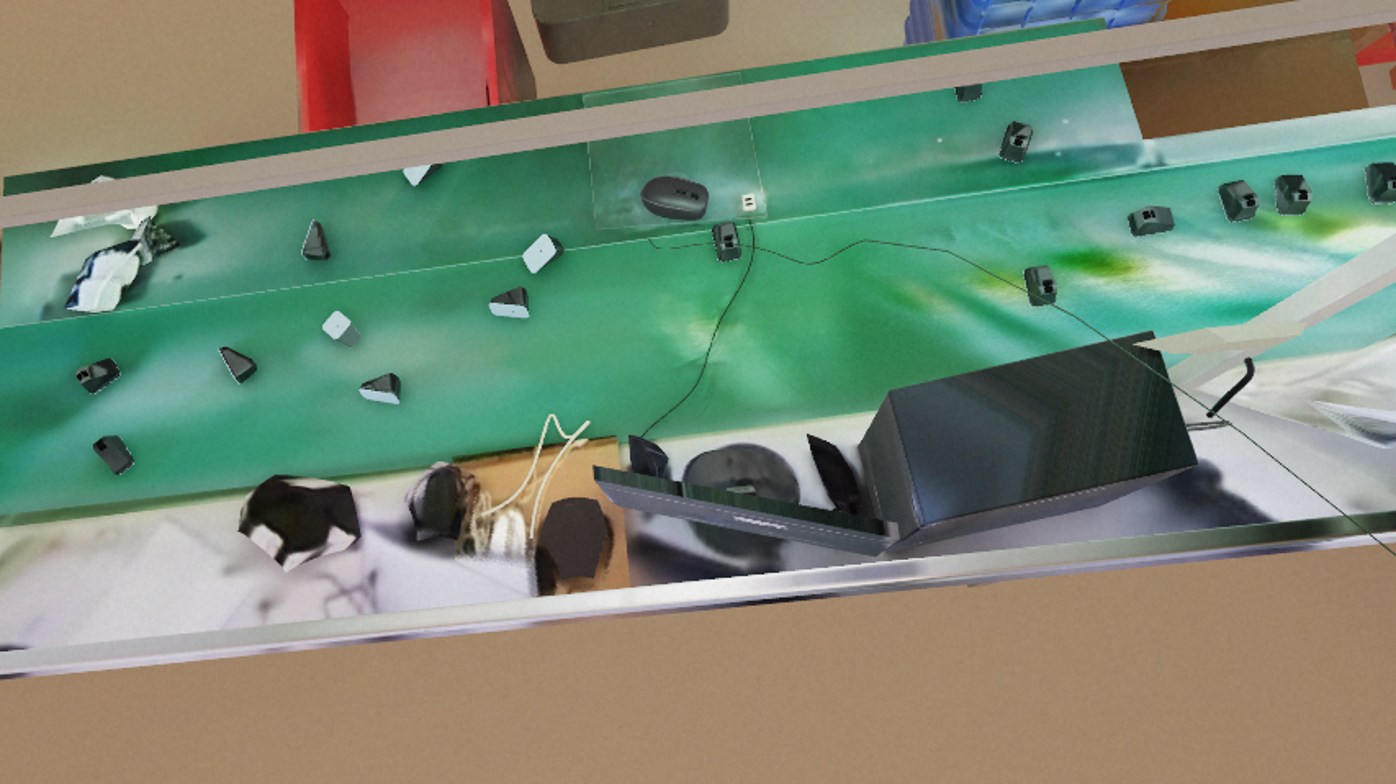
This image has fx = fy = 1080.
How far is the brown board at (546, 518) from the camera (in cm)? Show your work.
Real size ≈ 28.1 cm
Opposite edges: (463, 525), (623, 512)
Apparent size = sqrt((623 - 463)^2 + (525 - 512)^2) = 161 px
Depth = focal length * real size / apparent size = 1080 * 28.1 / 161 = 188.5 cm
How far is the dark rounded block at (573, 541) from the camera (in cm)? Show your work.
Real size ≈ 13.6 cm
Opposite edges: (573, 497), (573, 577)
Apparent size = 577 - 497 = 80 px
Depth = focal length * real size / apparent size = 1080 * 13.6 / 80 = 183.6 cm
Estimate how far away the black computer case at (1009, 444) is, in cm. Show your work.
Real size ≈ 46.4 cm
Opposite edges: (865, 478), (1179, 405)
Apparent size = sqrt((1179 - 865)^2 + (478 - 405)^2) = 322 px
Depth = focal length * real size / apparent size = 1080 * 46.4 / 322 = 155.6 cm
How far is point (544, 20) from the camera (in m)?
2.708
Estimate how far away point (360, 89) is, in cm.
257.7
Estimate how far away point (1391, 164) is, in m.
1.795
